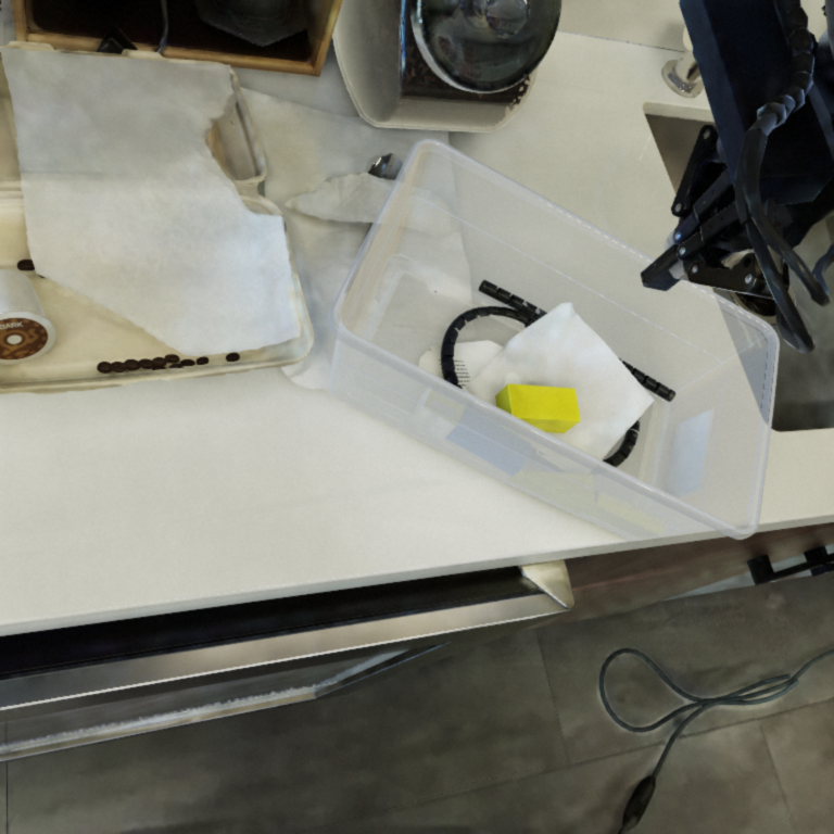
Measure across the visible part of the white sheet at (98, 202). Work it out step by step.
Physical size ≈ 14.6 cm
Opposite edges: (25, 213), (234, 183)
Size in pixels = sqrt((234 - 25)^2 + (213 - 183)^2) = 211 px
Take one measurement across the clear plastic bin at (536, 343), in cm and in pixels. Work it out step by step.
Physical size ≈ 33.4 cm
Opposite edges: (357, 253), (767, 459)
Size in pixels = sqrt((767 - 357)^2 + (459 - 253)^2) = 459 px
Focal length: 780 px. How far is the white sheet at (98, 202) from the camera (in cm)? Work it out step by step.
Depth = focal length * physical size / size in pixels = 780 * 14.6 / 211 = 54.0 cm
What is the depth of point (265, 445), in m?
0.567
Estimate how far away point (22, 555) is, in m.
0.483
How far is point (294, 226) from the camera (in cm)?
64.3
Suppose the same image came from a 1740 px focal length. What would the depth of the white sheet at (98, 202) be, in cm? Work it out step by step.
Depth = focal length * physical size / size in pixels = 1740 * 14.6 / 211 = 120.4 cm
